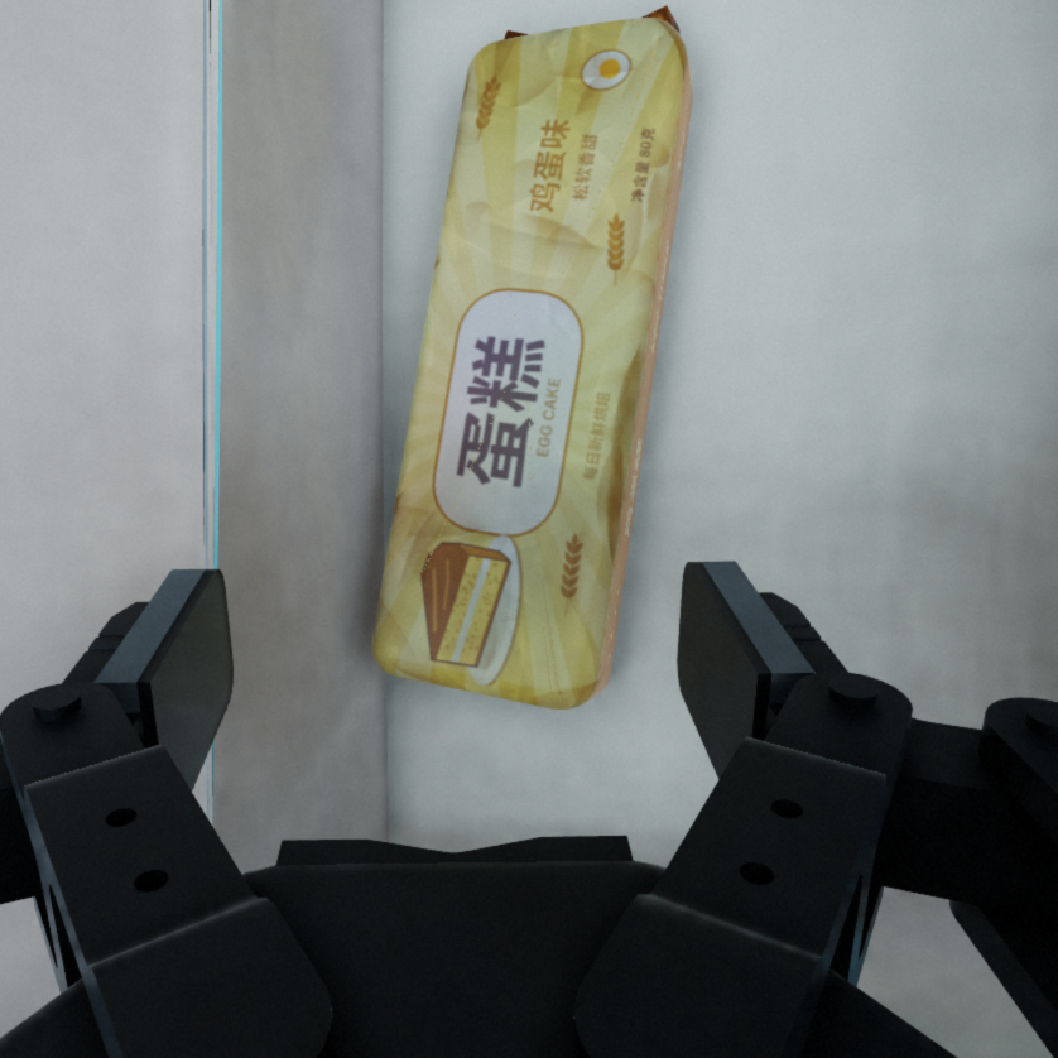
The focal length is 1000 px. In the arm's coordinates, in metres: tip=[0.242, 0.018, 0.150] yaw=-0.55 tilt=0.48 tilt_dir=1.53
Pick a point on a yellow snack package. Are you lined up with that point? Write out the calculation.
Yellow snack package: pixel (552, 506)
Where the gripper would land: (555, 605)
Error right in the image: about 0.000 m
Error up in the image: about 0.025 m
Image right, in the arm's axes = (cos(yaw), sin(yaw)) = (cos(-0.55), sin(-0.55)) = (0.853, -0.523)
Image up, in the arm's axes = (-sin(yaw), cos(yaw)) = (0.523, 0.853)
Move = error right * image right + error up * image up = 0.000 * (0.853, -0.523) + 0.025 * (0.523, 0.853) = (0.013, 0.021) m
Goal = tip + move = (0.242, 0.018) + (0.013, 0.021) = (0.255, 0.039) m
Length of the move = sqrt(0.013^2 + 0.021^2) = 0.025 m
Lined up (within 0.02 m)? 0.025 >= 0.02, so no
